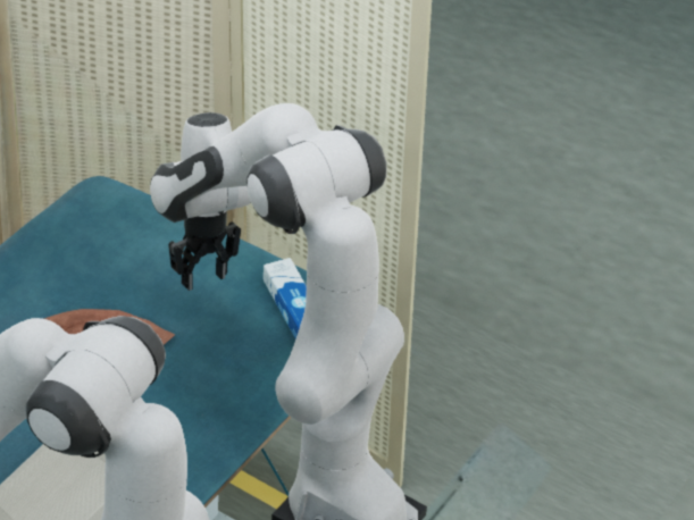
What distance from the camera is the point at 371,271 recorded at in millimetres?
2900

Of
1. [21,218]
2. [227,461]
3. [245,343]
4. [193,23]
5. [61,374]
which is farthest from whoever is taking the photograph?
[21,218]

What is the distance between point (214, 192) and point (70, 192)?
2.428 ft

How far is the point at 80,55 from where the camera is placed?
4.02 m

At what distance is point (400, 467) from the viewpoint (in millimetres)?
4250

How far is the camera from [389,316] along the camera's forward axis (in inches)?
121.41

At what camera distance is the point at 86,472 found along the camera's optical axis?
330.7cm

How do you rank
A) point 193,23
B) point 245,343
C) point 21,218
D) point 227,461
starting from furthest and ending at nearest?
point 21,218 → point 193,23 → point 245,343 → point 227,461

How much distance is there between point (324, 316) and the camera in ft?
9.62

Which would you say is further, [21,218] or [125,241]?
[21,218]

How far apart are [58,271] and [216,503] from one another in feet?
2.37

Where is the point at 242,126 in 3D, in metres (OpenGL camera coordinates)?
(-0.164, 0.210, -3.034)

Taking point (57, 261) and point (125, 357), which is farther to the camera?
point (57, 261)

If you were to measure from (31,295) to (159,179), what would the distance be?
0.56m

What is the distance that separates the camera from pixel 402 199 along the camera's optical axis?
3.77 meters

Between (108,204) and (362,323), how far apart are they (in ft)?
3.47

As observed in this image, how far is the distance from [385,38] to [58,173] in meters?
0.99

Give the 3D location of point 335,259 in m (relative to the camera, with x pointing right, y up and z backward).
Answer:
(-0.017, 0.001, -2.863)

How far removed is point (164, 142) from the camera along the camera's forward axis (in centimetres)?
412.0

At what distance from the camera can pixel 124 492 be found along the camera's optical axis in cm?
256.3

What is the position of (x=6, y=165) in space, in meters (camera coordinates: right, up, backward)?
(-0.750, 0.209, -4.256)

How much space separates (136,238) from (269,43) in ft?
1.53

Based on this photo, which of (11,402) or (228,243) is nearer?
(11,402)
